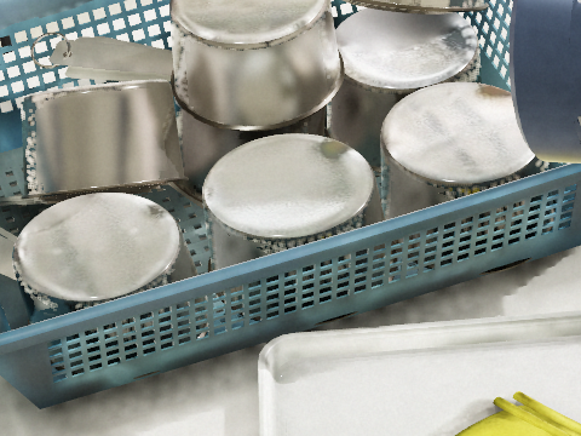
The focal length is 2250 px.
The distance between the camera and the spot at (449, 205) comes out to one thousand twenty millimetres.
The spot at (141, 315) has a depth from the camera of one thousand thirty-eight millimetres.
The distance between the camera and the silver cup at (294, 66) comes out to one thousand eighty-nine millimetres.
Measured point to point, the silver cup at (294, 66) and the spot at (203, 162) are seventy-eight millimetres apart.
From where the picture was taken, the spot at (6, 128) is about one thousand one hundred eighty-five millimetres away.
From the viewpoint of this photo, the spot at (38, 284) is one thousand thirty-six millimetres away.
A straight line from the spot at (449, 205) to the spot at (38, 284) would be one hundred ninety-two millimetres long.
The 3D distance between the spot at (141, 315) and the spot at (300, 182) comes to one hundred three millimetres.
